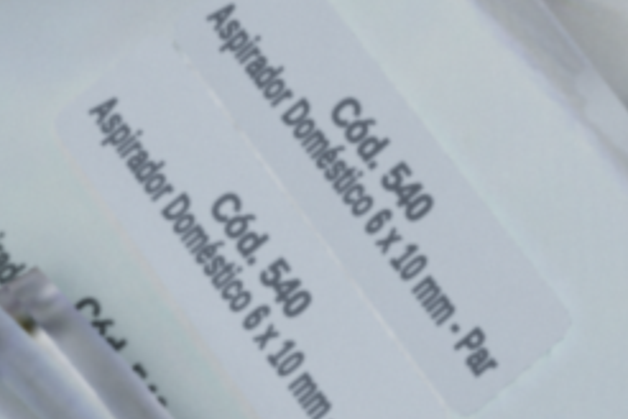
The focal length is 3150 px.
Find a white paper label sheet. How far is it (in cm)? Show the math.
Position in the image: (458, 310)
Edge pixels: (311, 222), (428, 131)
Apparent span = sqrt((428 - 311)^2 + (222 - 131)^2) = 148 px
Real span ≈ 1.3 cm
Depth = focal length * real span / apparent span = 3150 * 1.3 / 148 = 27.7 cm
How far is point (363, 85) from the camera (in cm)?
26.7
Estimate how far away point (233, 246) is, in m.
0.266
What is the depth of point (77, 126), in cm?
27.2
